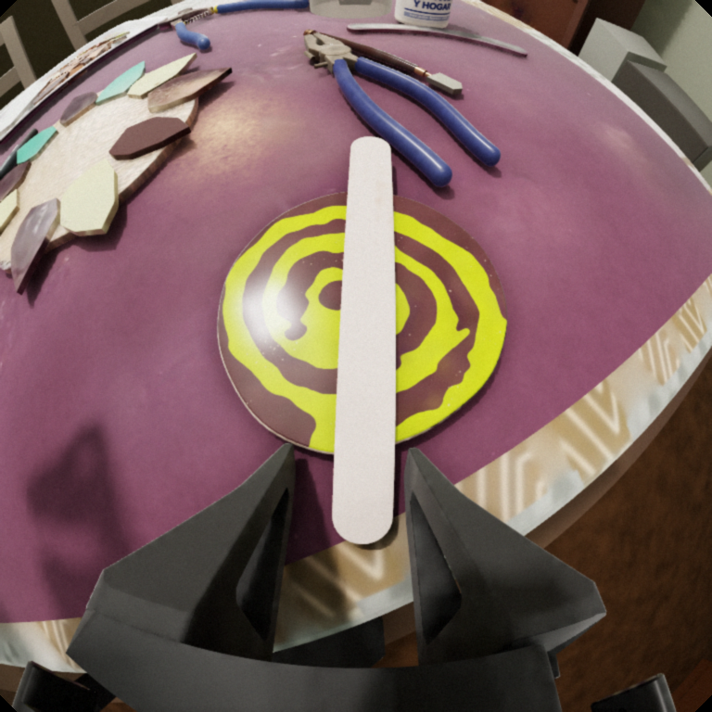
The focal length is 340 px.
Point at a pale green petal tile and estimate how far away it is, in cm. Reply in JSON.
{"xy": [147, 87], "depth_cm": 17.0}
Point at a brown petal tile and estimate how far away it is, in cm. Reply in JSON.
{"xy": [185, 83], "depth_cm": 16.7}
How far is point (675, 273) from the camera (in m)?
0.146
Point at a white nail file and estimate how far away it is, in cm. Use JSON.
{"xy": [371, 196], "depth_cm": 13.4}
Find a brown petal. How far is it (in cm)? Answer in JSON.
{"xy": [133, 142], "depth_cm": 14.8}
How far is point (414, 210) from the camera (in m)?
0.137
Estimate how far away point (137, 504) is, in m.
0.108
